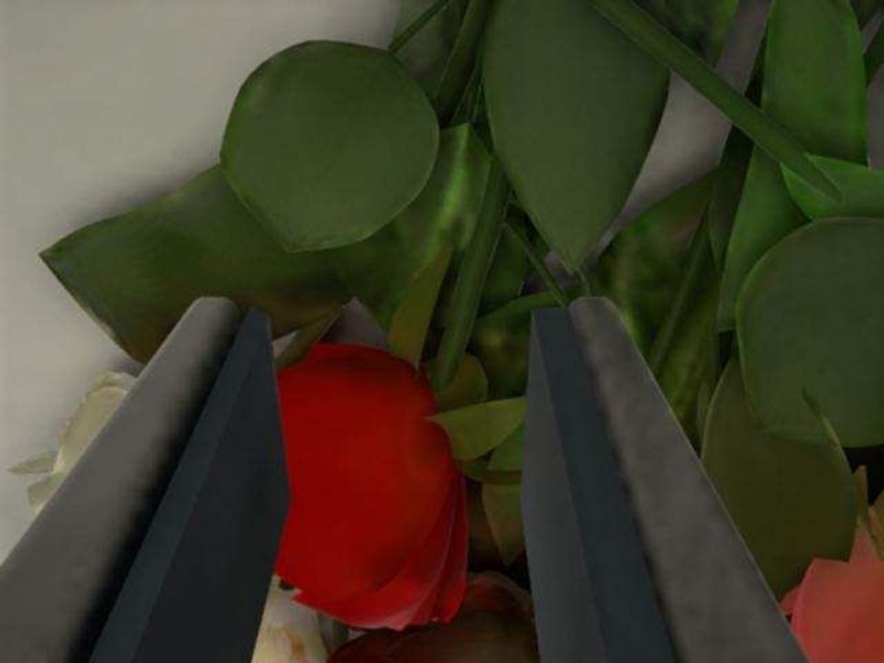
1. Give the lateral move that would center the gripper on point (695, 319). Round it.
right 6 cm
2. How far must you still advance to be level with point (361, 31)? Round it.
11 cm
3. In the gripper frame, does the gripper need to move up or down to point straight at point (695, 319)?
down
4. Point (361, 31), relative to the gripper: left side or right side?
left
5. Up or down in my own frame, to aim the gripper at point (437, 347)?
down
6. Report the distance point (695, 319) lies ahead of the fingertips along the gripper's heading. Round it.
9 cm
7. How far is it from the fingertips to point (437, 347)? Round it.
13 cm
